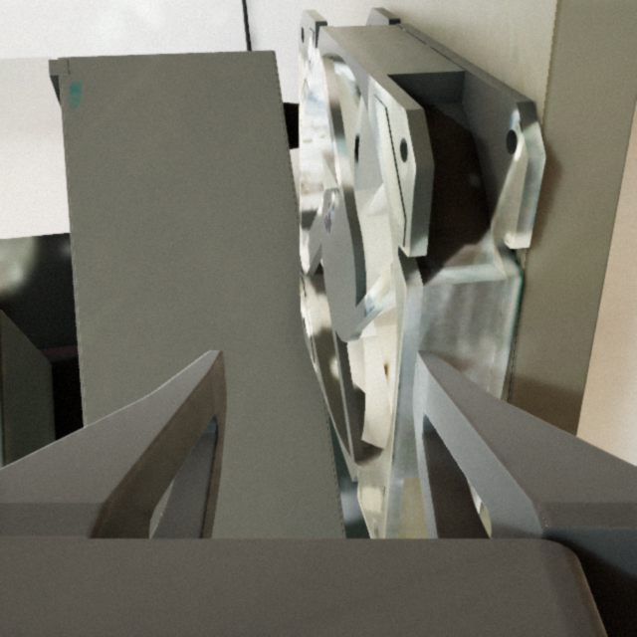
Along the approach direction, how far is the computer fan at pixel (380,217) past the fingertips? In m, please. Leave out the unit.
0.051
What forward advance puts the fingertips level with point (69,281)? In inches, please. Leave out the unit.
12.0
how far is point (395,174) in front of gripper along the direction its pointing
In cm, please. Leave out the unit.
0.9
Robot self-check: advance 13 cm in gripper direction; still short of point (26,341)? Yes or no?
Yes.
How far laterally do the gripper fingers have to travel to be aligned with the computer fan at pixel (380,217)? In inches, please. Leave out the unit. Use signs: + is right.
0.6
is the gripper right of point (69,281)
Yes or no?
Yes.
